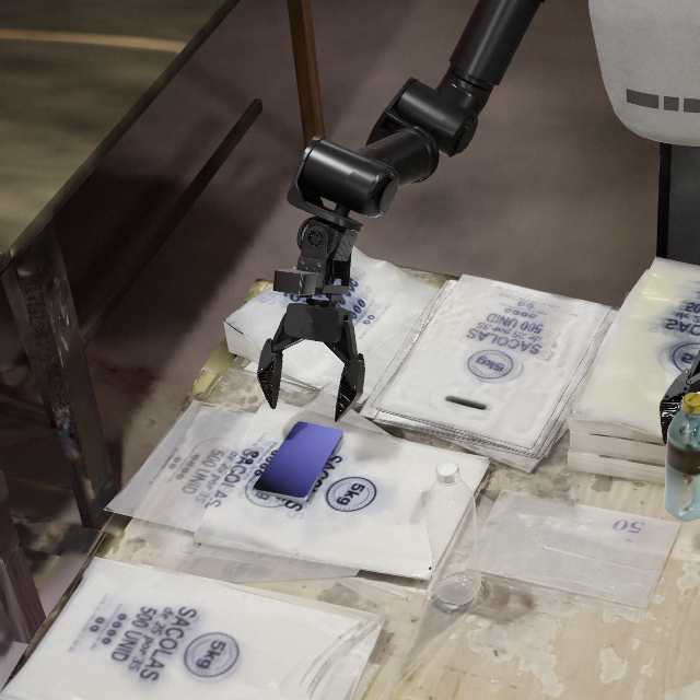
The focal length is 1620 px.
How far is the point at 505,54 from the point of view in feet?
7.834

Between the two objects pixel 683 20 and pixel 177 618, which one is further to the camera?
pixel 683 20

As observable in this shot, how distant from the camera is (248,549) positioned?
216.1 cm

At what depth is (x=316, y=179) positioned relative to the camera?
7.256 feet

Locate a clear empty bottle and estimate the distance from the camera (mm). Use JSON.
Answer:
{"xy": [459, 567], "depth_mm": 2014}

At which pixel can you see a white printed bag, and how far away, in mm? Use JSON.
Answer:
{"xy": [514, 371], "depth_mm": 2406}

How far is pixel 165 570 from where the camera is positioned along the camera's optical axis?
2.113 metres

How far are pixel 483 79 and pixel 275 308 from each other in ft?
1.551

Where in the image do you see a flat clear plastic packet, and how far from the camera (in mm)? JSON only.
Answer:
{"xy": [631, 558], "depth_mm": 2088}

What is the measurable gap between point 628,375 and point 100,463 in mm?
1409

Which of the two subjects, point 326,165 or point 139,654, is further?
point 326,165

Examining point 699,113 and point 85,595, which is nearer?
point 85,595

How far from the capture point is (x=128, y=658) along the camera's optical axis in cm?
198.6

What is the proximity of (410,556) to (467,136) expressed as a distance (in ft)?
2.178

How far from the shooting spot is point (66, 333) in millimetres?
3090

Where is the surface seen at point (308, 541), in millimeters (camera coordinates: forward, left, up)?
(2159, 55, -256)

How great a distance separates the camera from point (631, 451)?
219.1cm

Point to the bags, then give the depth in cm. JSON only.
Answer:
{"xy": [387, 352], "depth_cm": 248.6}

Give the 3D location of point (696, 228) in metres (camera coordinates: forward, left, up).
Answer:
(2.743, -0.586, 0.206)

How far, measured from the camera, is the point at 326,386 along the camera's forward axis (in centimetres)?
242.0

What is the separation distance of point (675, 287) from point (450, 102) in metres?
0.428
